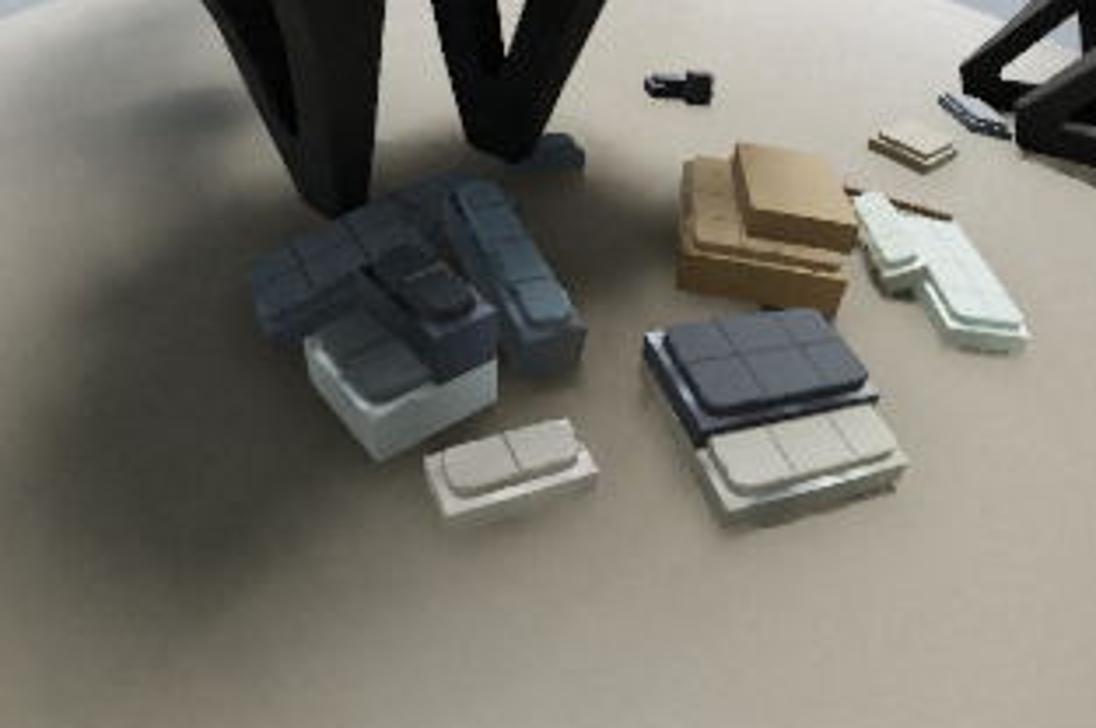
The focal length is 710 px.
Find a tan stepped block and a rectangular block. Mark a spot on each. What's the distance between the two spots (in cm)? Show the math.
Tan stepped block: at (768, 180), depth: about 9.9 cm
Rectangular block: at (379, 404), depth: about 6.9 cm
Difference in the image plane: about 5.9 cm
Depth difference = 9.9 - 6.9 = 3.0 cm
Distance = sqrt(difference in the image plane^2 + depth difference^2) = sqrt(5.9^2 + 3.0^2) = 6.6 cm
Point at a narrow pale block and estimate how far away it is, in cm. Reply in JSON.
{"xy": [880, 225], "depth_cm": 10.5}
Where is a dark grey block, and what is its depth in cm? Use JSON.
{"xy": [796, 344], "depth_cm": 7.7}
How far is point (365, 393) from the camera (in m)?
0.069
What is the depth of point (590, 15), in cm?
9.5
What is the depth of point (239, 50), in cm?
8.9
